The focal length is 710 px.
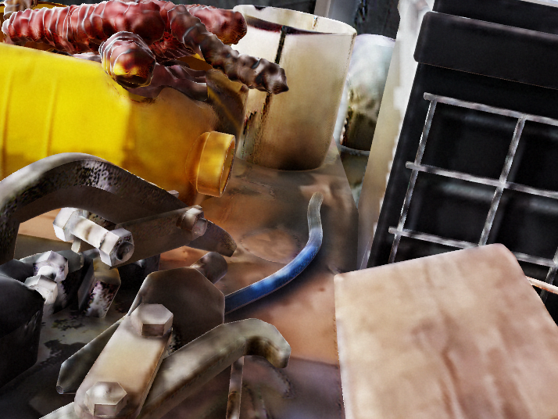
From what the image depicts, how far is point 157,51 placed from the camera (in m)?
0.484

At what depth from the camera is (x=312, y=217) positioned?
1.582 ft

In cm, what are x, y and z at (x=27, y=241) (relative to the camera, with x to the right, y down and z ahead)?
(-14.0, 1.8, 39.5)

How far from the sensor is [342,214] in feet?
1.708

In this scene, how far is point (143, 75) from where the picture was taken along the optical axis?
39.0cm

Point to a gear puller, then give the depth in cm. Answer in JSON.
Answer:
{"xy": [168, 303], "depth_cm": 31.0}

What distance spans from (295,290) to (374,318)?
0.334 ft

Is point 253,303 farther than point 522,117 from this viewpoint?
Yes

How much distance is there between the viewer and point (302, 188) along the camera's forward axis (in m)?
0.556

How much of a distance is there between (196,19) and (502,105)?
0.191 meters

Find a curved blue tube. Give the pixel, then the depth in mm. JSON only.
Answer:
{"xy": [316, 230], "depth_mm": 462}

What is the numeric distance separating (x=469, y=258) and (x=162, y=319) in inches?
5.98

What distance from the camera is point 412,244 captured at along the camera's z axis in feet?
1.217

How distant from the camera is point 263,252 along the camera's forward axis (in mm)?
441

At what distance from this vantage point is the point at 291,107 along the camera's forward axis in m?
0.558

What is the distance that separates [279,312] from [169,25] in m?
0.186

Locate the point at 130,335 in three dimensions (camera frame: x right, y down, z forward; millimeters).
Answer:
(-59, 50, 279)

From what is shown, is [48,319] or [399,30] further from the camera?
[399,30]

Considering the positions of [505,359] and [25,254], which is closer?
[505,359]
